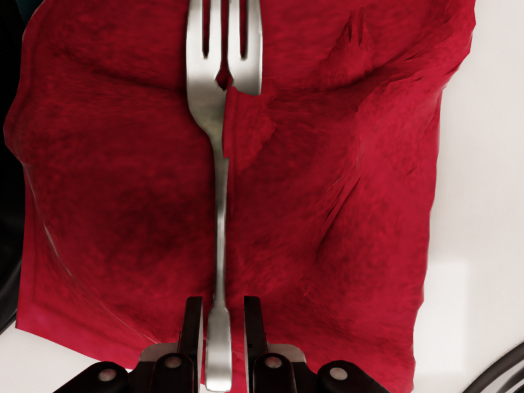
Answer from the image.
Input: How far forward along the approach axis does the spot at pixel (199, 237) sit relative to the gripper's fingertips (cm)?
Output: 1.6 cm.
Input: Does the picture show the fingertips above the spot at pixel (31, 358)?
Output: Yes.
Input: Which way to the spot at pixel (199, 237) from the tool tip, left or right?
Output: Left.
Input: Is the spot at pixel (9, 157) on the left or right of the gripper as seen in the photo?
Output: Left.
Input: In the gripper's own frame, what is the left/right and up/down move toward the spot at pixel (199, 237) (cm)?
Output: Left 1.1 cm and up 2.9 cm.
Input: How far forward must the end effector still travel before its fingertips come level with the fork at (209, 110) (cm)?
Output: 0.8 cm.
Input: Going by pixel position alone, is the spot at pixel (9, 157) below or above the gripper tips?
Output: Above.
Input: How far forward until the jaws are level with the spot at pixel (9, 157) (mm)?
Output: 34 mm.
